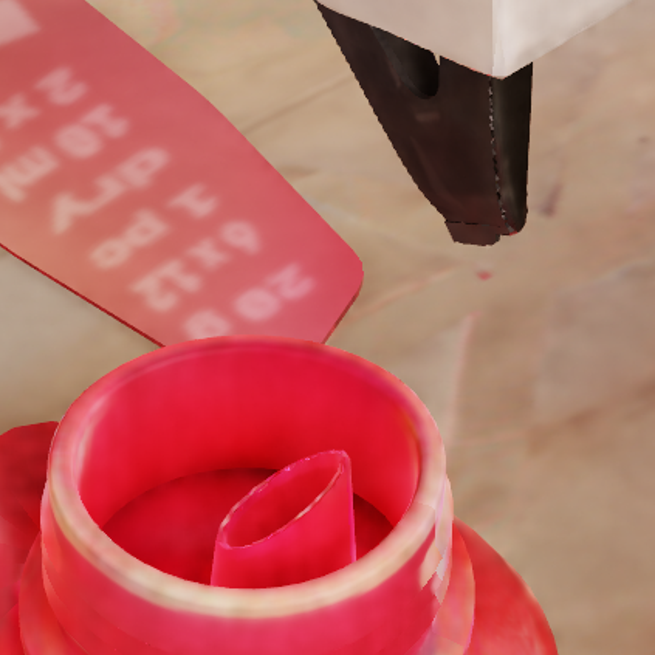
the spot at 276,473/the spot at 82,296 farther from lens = spot at 82,296
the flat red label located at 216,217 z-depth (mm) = 852
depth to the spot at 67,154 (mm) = 868
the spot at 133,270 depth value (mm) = 839
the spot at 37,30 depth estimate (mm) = 900
